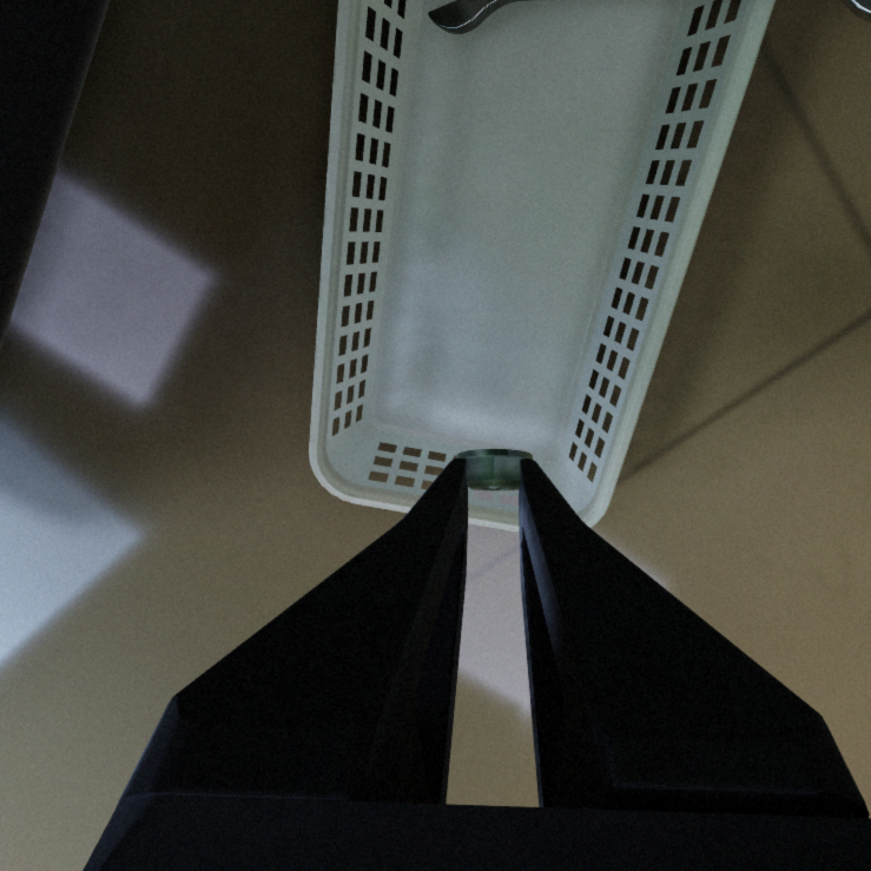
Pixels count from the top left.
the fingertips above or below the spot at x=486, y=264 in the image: Below.
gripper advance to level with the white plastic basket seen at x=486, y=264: 15 cm.
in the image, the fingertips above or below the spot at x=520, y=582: Above.
